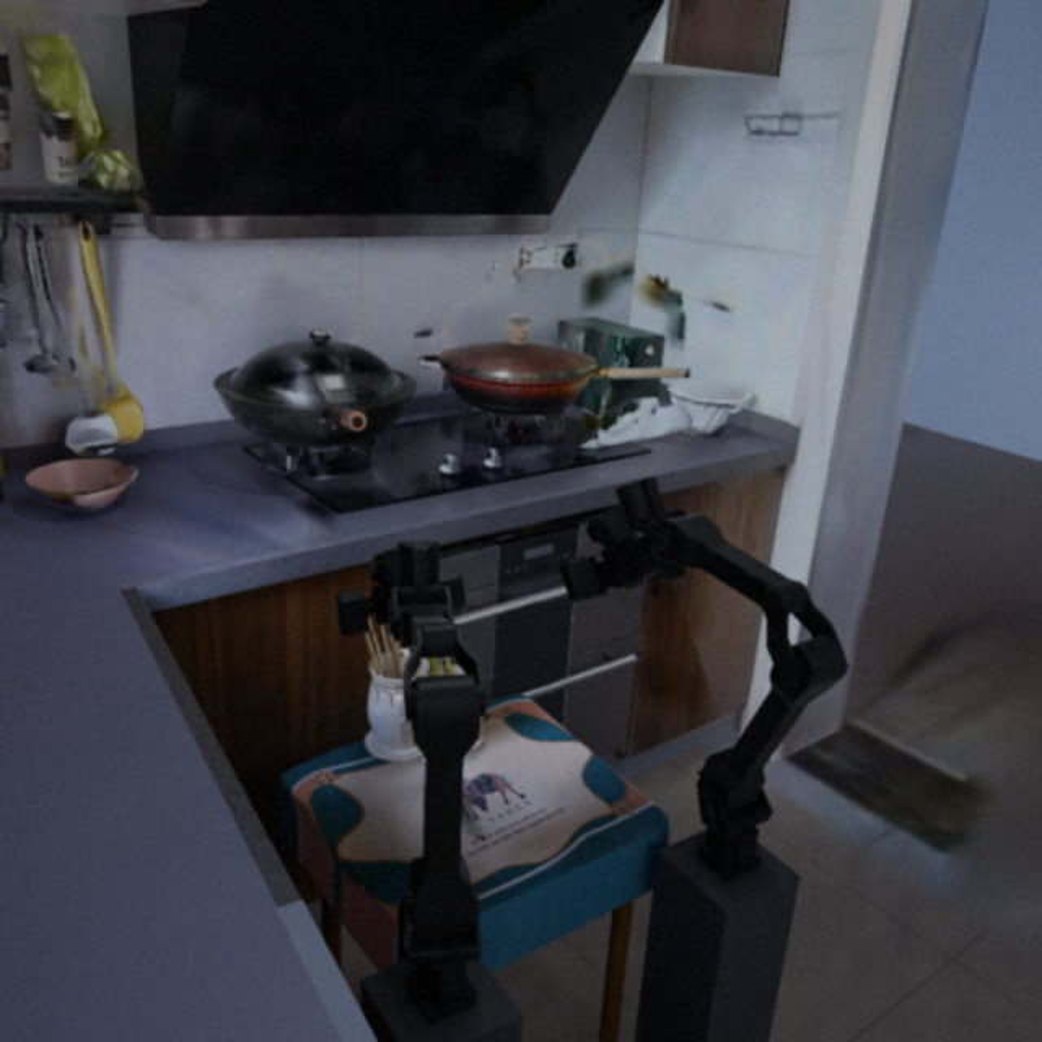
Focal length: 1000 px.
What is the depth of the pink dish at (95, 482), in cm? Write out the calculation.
Physical size ≈ 15.8 cm
Edge pixels: (29, 485), (126, 485)
Size in pixels = 126 − 29 = 97 px
Depth = focal length × physical size ÷ size in pixels = 1000 × 15.8 ÷ 97 = 162.9 cm
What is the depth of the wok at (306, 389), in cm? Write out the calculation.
Physical size ≈ 29.0 cm
Edge pixels: (246, 359), (386, 429)
Size in pixels = √((386 − 246)² + (429 − 359)²) = 157 px
Depth = focal length × physical size ÷ size in pixels = 1000 × 29.0 ÷ 157 = 184.7 cm
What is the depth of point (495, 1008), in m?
1.155
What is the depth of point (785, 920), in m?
1.407
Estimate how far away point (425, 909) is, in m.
1.108
